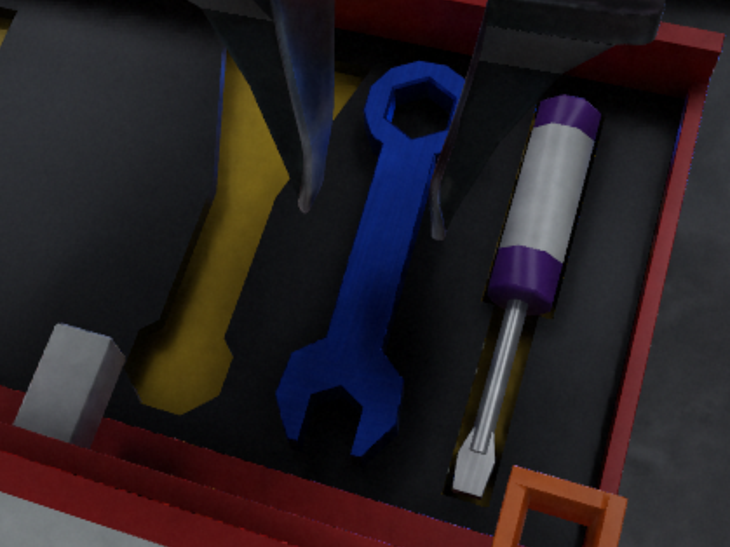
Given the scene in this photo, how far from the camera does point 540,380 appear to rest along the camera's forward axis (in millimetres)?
280

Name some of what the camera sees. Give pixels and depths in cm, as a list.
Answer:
- screwdriver (561, 183): 28.9 cm
- spanner (326, 366): 27.3 cm

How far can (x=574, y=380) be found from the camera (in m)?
0.279

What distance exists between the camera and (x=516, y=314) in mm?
282

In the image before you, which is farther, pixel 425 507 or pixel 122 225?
pixel 122 225

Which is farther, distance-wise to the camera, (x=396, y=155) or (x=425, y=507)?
(x=396, y=155)

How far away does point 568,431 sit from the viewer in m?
0.274

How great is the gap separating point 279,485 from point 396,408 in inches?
1.31

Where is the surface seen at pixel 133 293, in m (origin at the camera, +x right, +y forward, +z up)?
(-0.061, 0.294, -0.005)

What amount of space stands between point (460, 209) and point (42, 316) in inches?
4.47

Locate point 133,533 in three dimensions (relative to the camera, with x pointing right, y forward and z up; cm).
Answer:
(-4.2, 20.4, -4.8)

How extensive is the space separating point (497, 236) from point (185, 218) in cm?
8.3

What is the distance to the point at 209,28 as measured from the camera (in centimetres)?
32.6

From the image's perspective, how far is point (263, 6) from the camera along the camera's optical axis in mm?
211

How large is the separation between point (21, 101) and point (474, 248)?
0.449ft

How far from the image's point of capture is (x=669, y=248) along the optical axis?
0.929 ft

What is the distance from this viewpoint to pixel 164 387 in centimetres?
28.9
